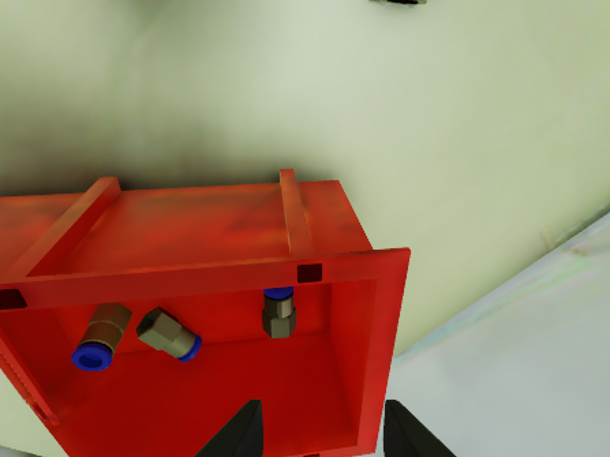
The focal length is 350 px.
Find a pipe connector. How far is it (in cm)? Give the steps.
Location: (158, 337)
Edge pixels: (143, 318), (196, 353)
Size in pixels = sqrt((196 - 143)^2 + (353 - 318)^2) = 64 px
Real size: about 3.2 cm
Distance = focal length * real size / size in pixels = 350 * 3.2 / 64 = 17.5 cm
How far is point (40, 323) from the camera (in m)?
0.161
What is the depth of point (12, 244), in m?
0.110
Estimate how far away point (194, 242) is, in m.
0.112
